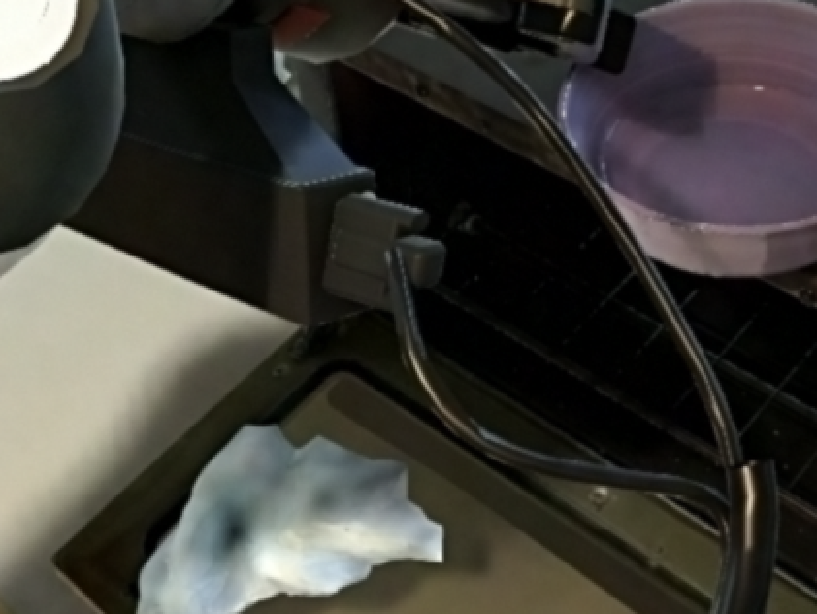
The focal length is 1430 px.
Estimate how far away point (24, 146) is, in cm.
24.9
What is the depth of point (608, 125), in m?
0.513
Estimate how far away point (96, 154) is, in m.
0.269
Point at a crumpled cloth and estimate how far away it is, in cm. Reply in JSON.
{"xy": [266, 545], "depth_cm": 59.9}
